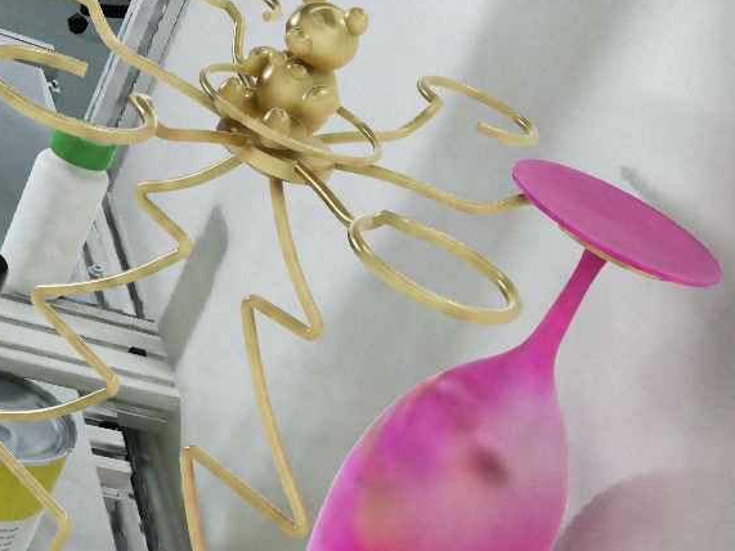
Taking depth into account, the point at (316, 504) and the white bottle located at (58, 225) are 29.2 cm apart.
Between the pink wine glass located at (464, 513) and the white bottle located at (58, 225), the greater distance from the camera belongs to the white bottle.
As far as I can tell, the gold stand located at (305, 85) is 45.3 cm from the camera.
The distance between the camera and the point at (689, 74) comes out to 54.3 cm.
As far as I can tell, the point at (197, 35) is 105.1 cm from the camera.
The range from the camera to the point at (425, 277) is 67.4 cm.
